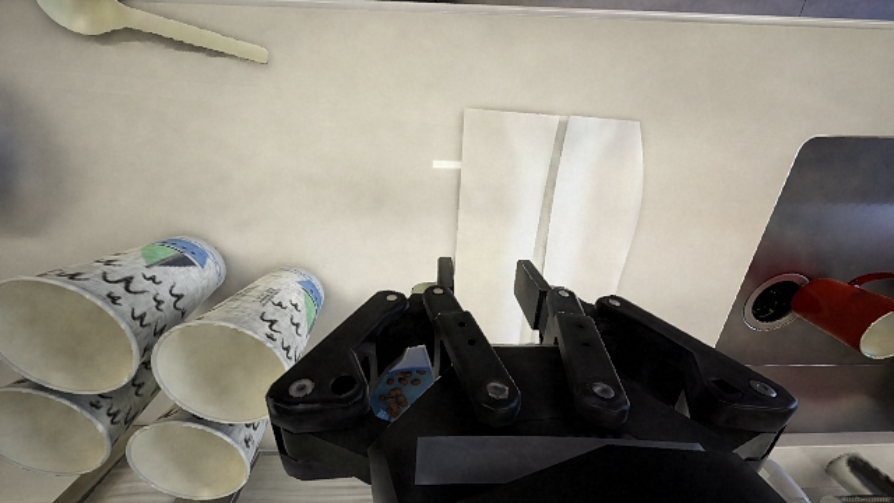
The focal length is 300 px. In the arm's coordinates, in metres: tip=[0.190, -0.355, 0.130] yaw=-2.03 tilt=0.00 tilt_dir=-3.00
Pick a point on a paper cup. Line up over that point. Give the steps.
Paper cup: pixel (53, 341)
Going straight down, the gripper lands at: (463, 216)
Error right in the image: about -0.292 m
Error up in the image: about -0.077 m
Image right, in the arm's axes = (cos(yaw), sin(yaw)) = (cos(-2.03), sin(-2.03)) = (-0.443, -0.896)
Image up, in the arm's axes = (-sin(yaw), cos(yaw)) = (0.896, -0.443)
Move = error right * image right + error up * image up = -0.292 * (-0.443, -0.896) + (-0.077) * (0.896, -0.443) = (0.060, 0.296) m
Goal = tip + move = (0.190, -0.355) + (0.060, 0.296) = (0.250, -0.059) m
Length of the move = sqrt(0.060^2 + 0.296^2) = 0.302 m
Lined up before the move (within 0.02 m)? 0.302 >= 0.02, so no
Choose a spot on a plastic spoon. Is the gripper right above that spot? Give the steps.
Plastic spoon: pixel (85, 10)
Going straight down, the gripper lands at: (463, 216)
Error right in the image: about -0.281 m
Error up in the image: about 0.141 m
Image right, in the arm's axes = (cos(yaw), sin(yaw)) = (cos(-2.03), sin(-2.03)) = (-0.443, -0.896)
Image up, in the arm's axes = (-sin(yaw), cos(yaw)) = (0.896, -0.443)
Move = error right * image right + error up * image up = -0.281 * (-0.443, -0.896) + 0.141 * (0.896, -0.443) = (0.251, 0.189) m
Goal = tip + move = (0.190, -0.355) + (0.251, 0.189) = (0.441, -0.166) m
Length of the move = sqrt(0.251^2 + 0.189^2) = 0.314 m
Lined up (within 0.02 m)? 0.314 >= 0.02, so no
